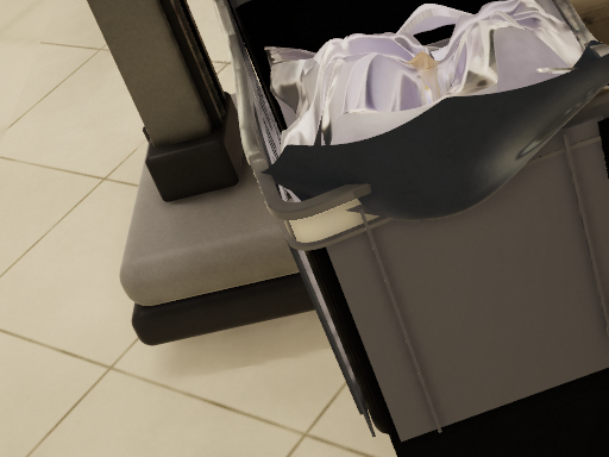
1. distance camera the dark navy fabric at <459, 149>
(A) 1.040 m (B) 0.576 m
A
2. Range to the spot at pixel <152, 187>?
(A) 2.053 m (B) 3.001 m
A
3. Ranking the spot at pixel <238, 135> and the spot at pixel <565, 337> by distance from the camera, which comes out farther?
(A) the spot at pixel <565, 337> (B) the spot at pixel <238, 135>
B
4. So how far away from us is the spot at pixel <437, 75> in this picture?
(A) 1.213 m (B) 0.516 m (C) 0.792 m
A
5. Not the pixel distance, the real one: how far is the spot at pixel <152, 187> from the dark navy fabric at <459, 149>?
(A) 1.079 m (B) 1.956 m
A
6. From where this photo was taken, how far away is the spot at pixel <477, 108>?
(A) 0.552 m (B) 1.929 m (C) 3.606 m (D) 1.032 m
D
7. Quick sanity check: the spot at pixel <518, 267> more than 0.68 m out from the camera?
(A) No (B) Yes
B
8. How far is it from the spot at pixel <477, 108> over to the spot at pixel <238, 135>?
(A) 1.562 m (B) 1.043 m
B
